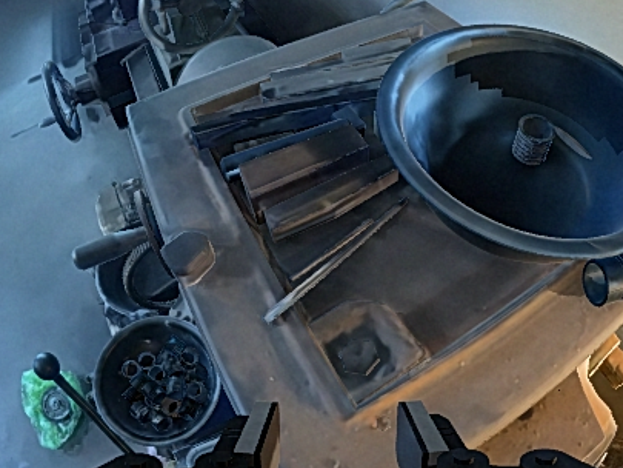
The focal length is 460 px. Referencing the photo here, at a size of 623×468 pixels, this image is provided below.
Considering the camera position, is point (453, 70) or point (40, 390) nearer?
point (453, 70)

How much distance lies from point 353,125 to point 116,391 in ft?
1.868

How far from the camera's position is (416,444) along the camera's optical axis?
0.109m

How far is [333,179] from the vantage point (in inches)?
11.75

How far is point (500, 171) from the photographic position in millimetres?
306

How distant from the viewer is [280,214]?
286mm

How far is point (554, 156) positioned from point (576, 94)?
5.2 cm

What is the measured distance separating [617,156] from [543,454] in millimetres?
273

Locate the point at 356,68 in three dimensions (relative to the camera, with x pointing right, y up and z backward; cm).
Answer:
(3.7, 13.6, -36.2)

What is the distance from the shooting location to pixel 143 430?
2.034 ft

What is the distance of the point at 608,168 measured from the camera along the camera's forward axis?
283mm

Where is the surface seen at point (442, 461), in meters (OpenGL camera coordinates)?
(0.029, -0.053, -0.095)

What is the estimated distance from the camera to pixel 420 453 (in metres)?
0.104

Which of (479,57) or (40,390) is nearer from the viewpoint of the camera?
(479,57)

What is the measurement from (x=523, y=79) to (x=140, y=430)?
657mm

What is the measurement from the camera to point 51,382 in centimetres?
132.0

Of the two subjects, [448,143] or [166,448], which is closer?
[448,143]
